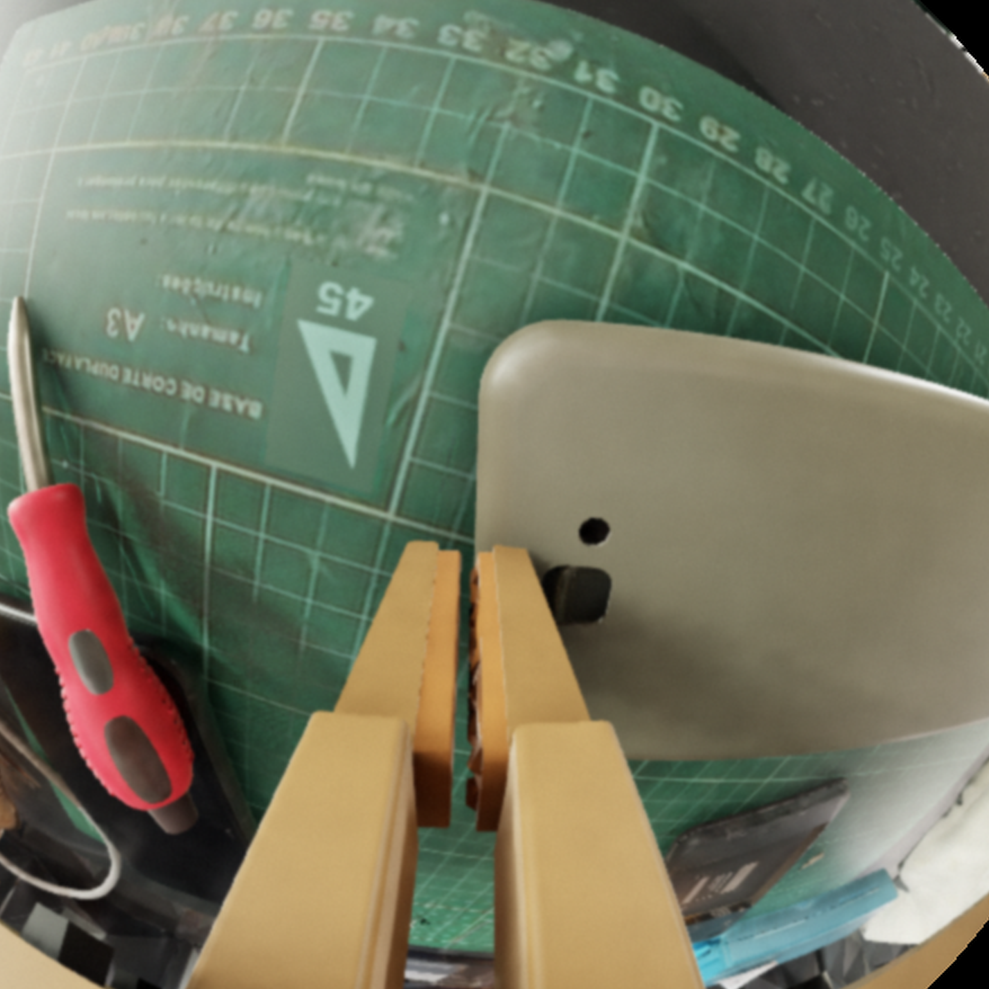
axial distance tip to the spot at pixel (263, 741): 0.9 cm
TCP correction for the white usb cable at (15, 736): Left 16.4 cm / down 9.0 cm
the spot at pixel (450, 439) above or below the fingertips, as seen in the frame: Above
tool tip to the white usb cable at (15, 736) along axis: 0.6 cm
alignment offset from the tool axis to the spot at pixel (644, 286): Right 2.5 cm / up 4.2 cm
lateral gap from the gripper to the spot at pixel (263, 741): Left 4.5 cm
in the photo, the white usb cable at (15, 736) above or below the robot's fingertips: Below
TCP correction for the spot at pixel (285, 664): Left 3.4 cm / down 2.6 cm
